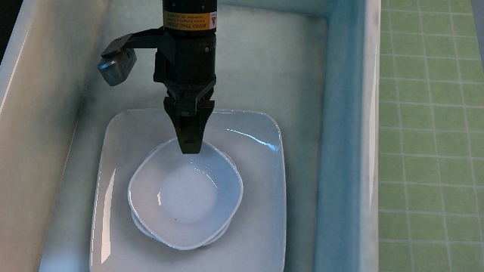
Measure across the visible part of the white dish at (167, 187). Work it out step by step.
True span ≈ 12.8 cm
Edges: (147, 231), (223, 154)
Apparent span = √((223 - 147)² + (231 - 154)²) = 108 px
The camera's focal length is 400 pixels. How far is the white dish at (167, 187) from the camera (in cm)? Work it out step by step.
Depth = focal length × true span / apparent span = 400 × 12.8 / 108 = 47.4 cm
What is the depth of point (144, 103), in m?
0.562
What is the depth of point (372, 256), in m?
0.366
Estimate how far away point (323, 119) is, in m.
0.554
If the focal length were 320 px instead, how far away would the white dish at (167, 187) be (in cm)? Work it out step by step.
Depth = focal length × true span / apparent span = 320 × 12.8 / 108 = 37.9 cm
